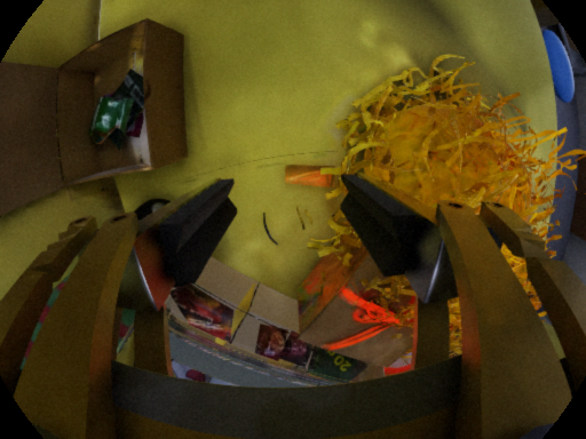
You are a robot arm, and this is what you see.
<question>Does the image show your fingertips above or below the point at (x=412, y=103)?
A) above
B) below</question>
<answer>B</answer>
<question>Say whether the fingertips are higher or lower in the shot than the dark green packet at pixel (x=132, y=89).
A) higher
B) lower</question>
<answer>B</answer>
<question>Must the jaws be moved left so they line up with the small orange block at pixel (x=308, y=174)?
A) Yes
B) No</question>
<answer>B</answer>
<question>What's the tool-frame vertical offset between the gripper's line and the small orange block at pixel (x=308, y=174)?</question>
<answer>Up by 0.2 cm</answer>
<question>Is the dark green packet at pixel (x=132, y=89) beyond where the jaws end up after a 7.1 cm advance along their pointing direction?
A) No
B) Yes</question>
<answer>A</answer>
